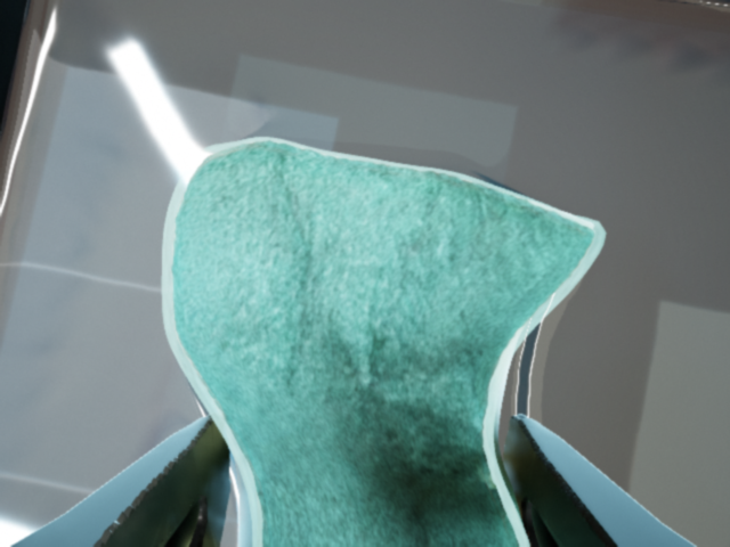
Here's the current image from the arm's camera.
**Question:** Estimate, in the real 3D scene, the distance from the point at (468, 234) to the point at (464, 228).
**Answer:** around 1 millimeter

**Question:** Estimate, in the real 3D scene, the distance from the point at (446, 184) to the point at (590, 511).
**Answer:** around 48 millimeters

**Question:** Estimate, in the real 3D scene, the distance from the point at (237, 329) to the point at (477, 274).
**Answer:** around 38 millimeters

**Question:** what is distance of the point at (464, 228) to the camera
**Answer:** around 75 millimeters

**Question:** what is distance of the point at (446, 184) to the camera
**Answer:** around 77 millimeters

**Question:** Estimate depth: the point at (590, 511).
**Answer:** around 62 millimeters

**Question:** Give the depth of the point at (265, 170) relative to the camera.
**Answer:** around 77 millimeters

